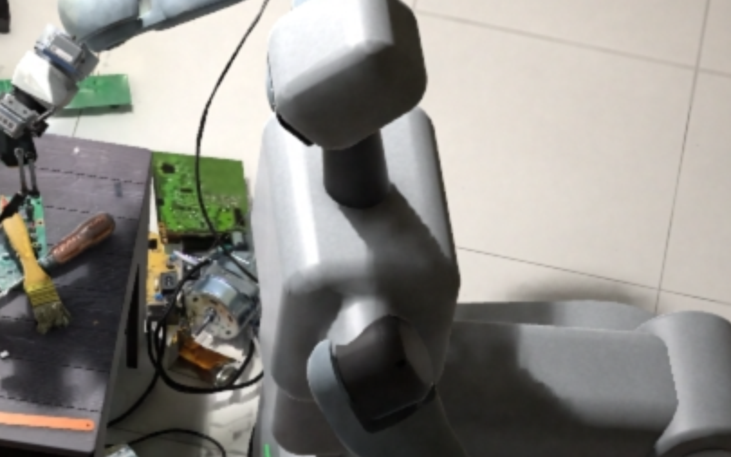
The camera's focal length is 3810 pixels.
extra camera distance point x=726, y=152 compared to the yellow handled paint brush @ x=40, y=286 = 0.80m.
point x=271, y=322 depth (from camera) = 4.28m.
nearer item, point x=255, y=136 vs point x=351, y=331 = Point x=351, y=331.
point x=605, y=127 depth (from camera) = 5.43m.
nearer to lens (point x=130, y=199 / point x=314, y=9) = Point x=314, y=9.
